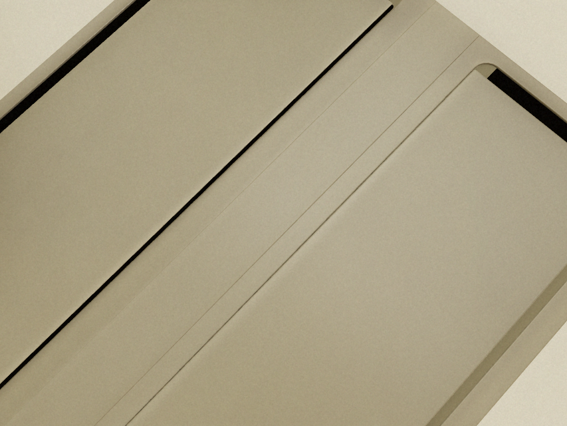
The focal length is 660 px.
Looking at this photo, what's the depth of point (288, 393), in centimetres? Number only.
33.1
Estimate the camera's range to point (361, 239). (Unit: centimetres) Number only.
35.0
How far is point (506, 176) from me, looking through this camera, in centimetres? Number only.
35.6
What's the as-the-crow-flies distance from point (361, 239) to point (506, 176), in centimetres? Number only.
8.7
